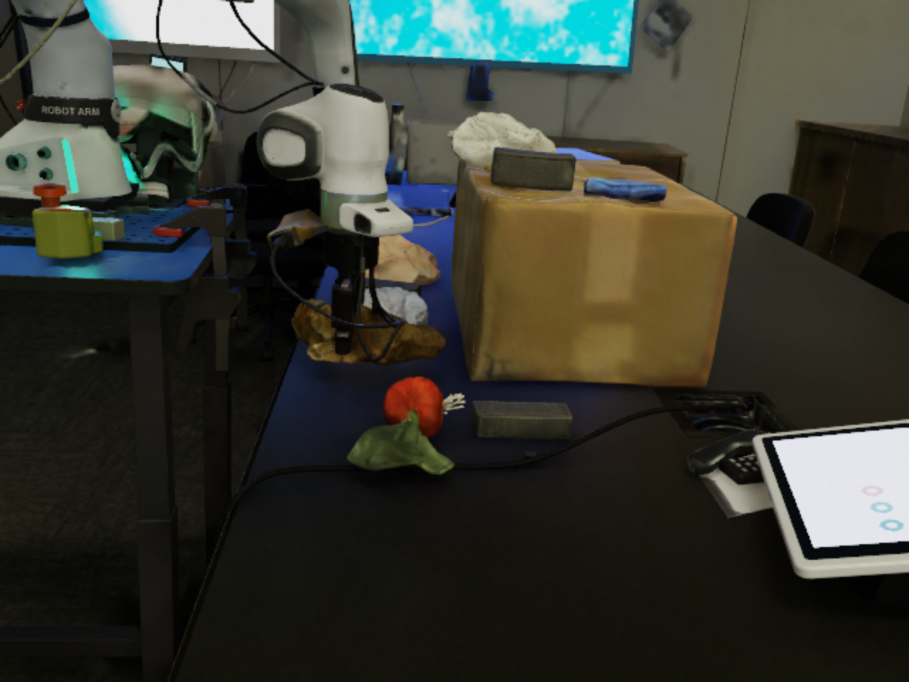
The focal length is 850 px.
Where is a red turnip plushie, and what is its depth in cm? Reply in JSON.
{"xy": [374, 451], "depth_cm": 93.9}
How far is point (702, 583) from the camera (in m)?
0.798
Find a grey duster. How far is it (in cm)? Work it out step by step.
Pixel: (524, 424)
Opposite edges: (471, 419), (572, 421)
Size in pixels = sqrt((572 - 471)**2 + (421 - 419)**2) = 101 px
True size ~ 12.5 cm
Distance from the camera = focal length * true size / size in pixels = 850 * 12.5 / 101 = 105.2 cm
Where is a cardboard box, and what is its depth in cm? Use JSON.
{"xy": [546, 273], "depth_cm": 119.3}
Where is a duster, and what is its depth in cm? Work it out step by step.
Pixel: (541, 176)
Opposite edges: (491, 165), (573, 173)
Size in pixels = sqrt((573 - 491)**2 + (173 - 165)**2) = 82 px
True size ~ 12.3 cm
Distance from the camera = focal length * true size / size in pixels = 850 * 12.3 / 82 = 127.5 cm
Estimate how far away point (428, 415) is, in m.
1.013
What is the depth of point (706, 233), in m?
1.185
